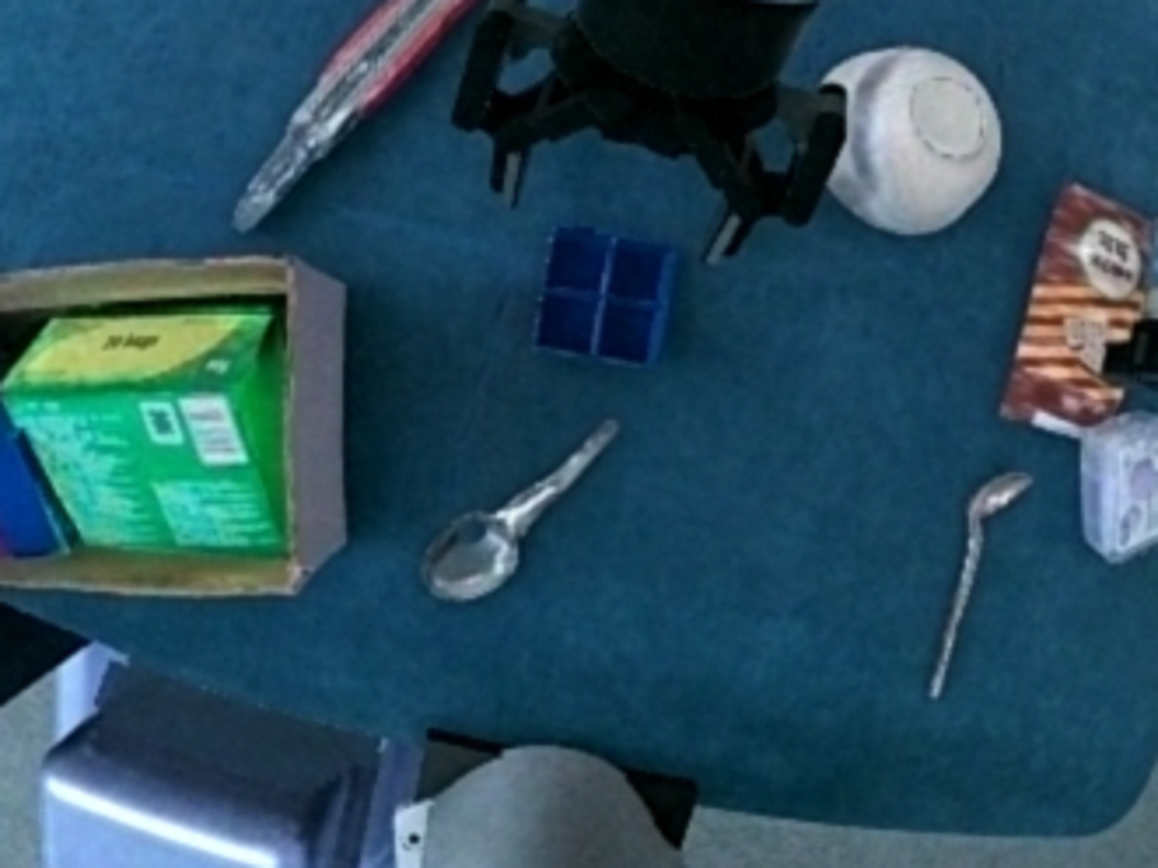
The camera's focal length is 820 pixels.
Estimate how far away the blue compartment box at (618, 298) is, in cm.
41.3
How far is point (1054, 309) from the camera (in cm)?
48.2
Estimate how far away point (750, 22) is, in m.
0.21
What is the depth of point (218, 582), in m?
0.33
